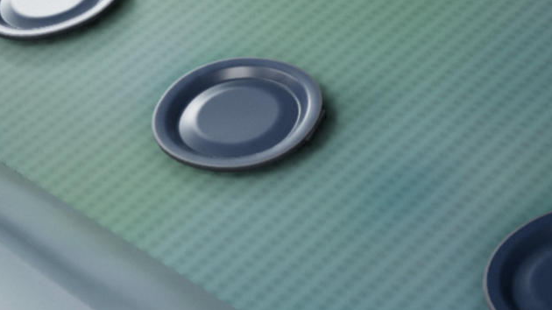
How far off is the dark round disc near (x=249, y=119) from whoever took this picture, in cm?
60.5
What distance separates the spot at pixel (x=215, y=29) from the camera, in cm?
65.7
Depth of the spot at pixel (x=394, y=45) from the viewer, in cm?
63.1
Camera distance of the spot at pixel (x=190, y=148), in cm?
59.9
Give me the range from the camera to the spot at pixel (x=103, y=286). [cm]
54.0
